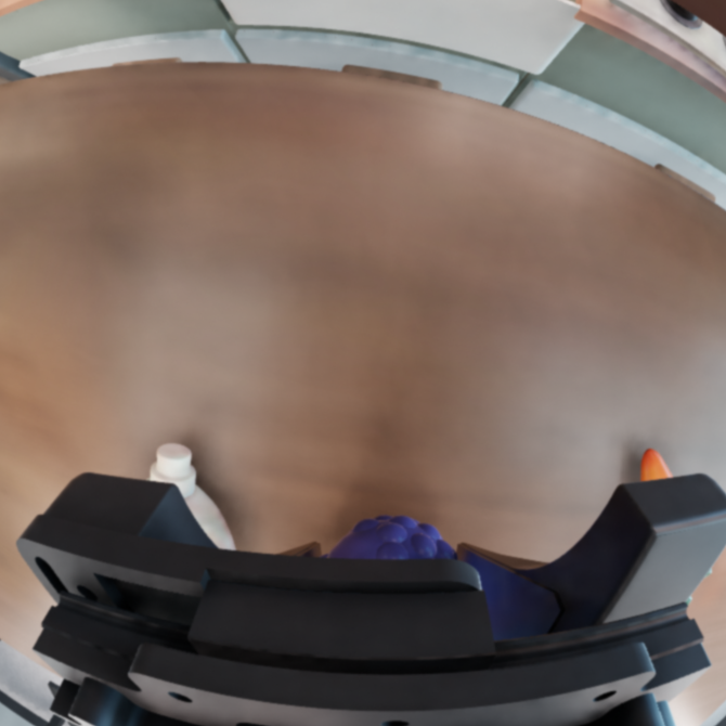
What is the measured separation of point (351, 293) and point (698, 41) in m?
0.320

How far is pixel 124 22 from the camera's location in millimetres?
258

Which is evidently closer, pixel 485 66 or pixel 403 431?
pixel 403 431

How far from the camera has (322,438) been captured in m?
0.155

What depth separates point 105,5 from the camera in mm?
223

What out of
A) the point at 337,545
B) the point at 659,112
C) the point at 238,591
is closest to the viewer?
the point at 238,591

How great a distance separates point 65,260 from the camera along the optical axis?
0.143 metres

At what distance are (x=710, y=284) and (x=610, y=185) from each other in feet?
0.220

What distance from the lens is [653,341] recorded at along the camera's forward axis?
14.2 cm

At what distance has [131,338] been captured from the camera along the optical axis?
149mm

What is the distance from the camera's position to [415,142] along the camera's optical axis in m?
0.131

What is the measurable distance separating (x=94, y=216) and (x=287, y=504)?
0.146 metres

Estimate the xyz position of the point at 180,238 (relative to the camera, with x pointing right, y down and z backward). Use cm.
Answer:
(-6.9, -4.7, -14.1)

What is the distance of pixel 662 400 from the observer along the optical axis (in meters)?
0.147

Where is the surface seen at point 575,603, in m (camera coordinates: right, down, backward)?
(0.037, 0.041, -0.056)

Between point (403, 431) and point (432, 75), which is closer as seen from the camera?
point (403, 431)

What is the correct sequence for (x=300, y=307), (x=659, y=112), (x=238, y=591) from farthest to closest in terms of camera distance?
1. (x=659, y=112)
2. (x=300, y=307)
3. (x=238, y=591)

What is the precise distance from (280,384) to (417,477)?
6.4 cm

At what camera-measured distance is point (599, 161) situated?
5.04 inches

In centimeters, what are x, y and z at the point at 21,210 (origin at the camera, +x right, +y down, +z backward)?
(-16.2, -7.3, -13.9)

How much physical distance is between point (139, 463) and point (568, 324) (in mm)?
188

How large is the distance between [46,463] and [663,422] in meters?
0.300

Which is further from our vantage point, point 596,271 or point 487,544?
point 487,544
